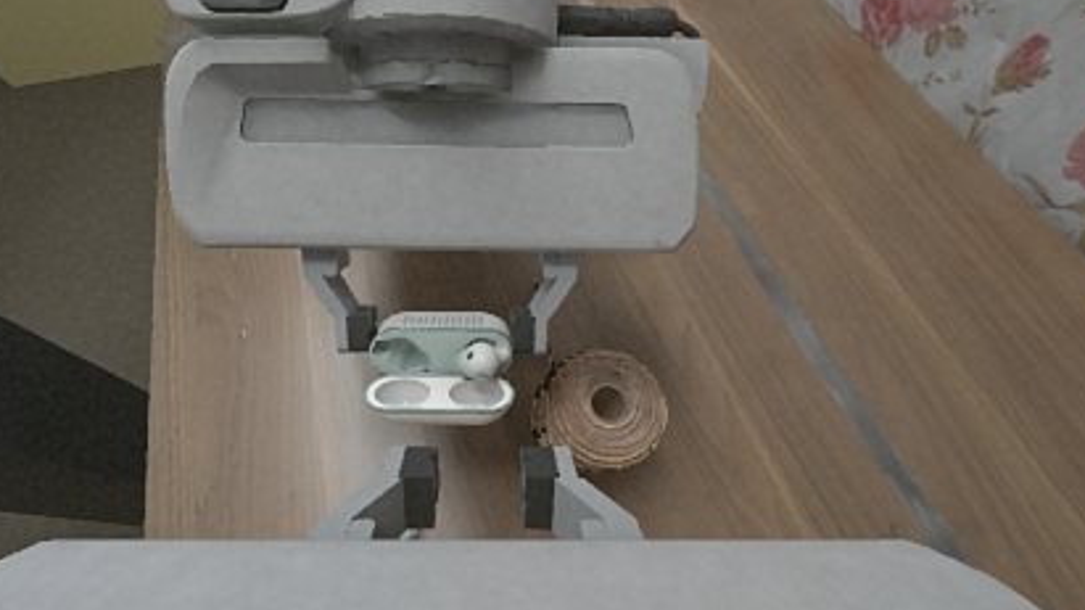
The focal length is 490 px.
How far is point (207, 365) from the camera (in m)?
0.351
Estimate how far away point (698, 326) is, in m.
0.373
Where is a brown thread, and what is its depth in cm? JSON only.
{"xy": [611, 405], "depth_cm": 28.6}
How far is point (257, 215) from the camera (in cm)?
18.5
